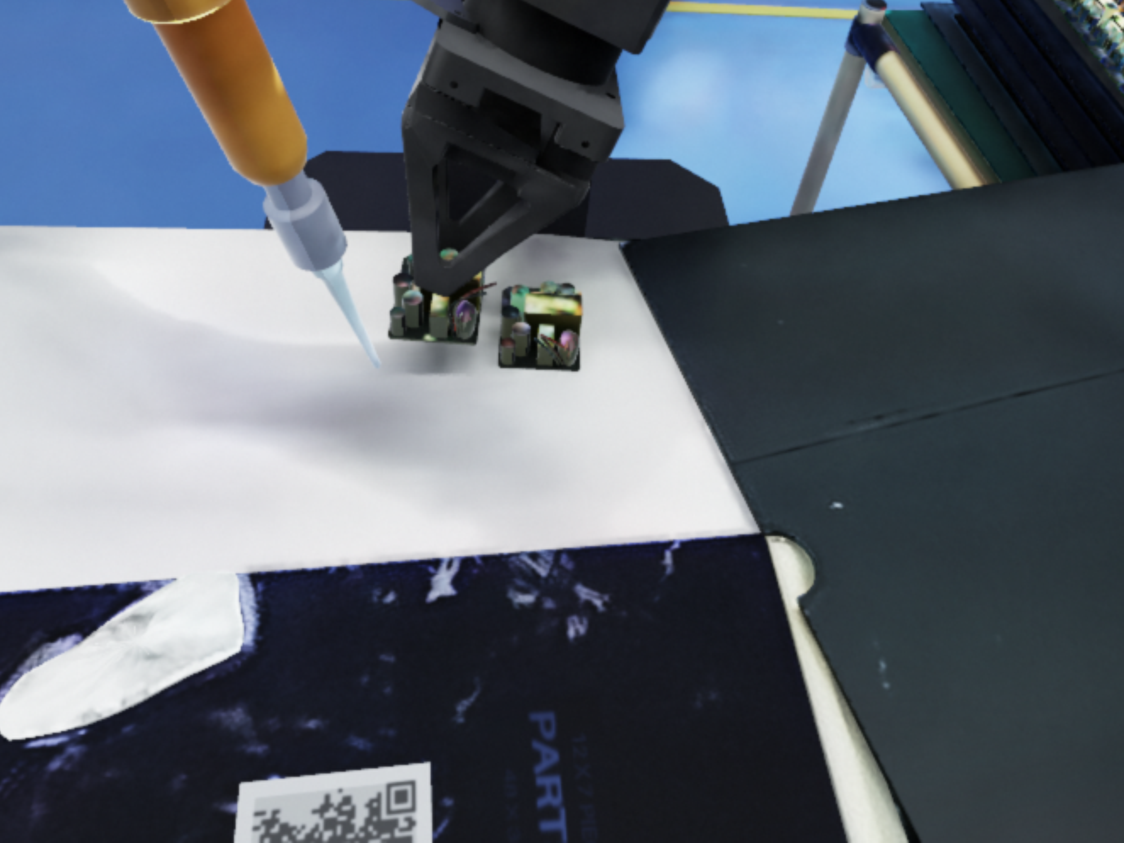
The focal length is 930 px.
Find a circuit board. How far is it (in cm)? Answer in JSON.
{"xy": [541, 338], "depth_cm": 38.8}
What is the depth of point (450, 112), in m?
0.307
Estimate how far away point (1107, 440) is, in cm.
40.5
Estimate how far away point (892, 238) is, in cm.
47.8
